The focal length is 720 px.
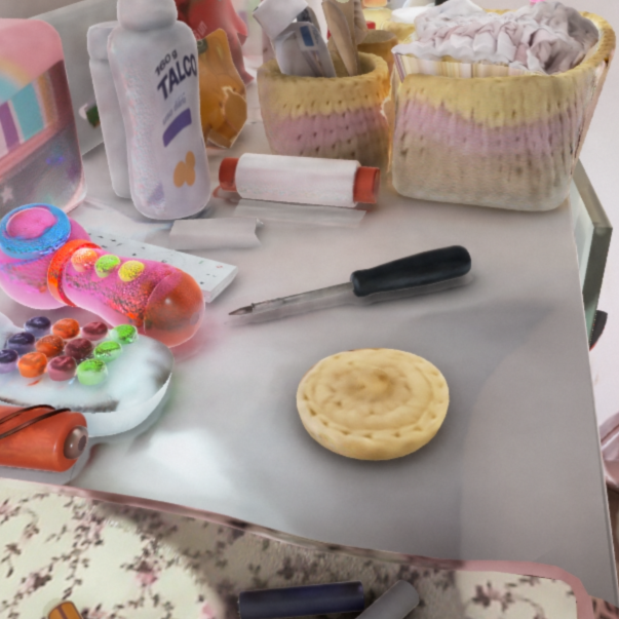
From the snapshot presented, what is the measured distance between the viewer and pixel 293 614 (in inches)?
9.79

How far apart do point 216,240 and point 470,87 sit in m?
0.22

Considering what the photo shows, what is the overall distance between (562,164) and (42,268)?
0.38 metres

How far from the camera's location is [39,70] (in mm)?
526

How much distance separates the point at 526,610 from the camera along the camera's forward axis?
251 mm

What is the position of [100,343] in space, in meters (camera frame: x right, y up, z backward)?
(-0.110, -0.018, -0.379)

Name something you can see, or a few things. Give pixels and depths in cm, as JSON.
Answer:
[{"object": "white bottle", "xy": [167, 68], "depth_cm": 50.5}, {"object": "pink toy microphone", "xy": [24, 245], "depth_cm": 42.3}, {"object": "woven basket", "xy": [497, 144], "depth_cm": 54.0}, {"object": "orange cylinder", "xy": [49, 446], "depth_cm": 32.4}]

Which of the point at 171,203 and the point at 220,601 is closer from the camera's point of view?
the point at 220,601

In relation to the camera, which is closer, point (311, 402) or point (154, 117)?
point (311, 402)

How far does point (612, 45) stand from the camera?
58.1cm

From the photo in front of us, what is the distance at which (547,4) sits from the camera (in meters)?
0.61

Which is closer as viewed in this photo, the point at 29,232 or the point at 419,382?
the point at 419,382

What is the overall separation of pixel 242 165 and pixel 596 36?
0.32m

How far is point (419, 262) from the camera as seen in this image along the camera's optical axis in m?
0.46

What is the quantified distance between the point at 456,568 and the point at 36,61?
17.83 inches

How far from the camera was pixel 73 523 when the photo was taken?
0.966 feet

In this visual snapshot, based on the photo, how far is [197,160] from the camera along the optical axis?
55.8 cm

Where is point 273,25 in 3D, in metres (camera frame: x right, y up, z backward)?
(-0.029, 0.226, -0.572)
